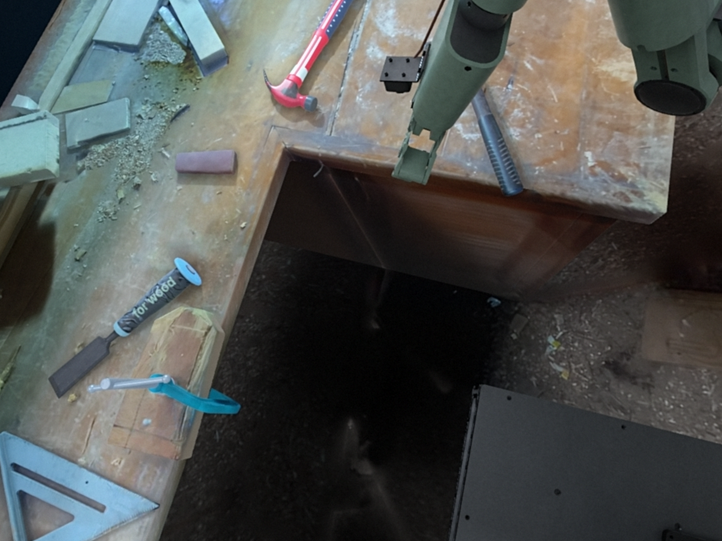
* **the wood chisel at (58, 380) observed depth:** 65.0 centimeters.
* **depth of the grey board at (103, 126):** 76.7 centimeters.
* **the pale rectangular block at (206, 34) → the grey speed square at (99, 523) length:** 78.0 centimeters.
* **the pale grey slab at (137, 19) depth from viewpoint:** 82.5 centimeters.
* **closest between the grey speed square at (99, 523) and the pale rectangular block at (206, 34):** The grey speed square.
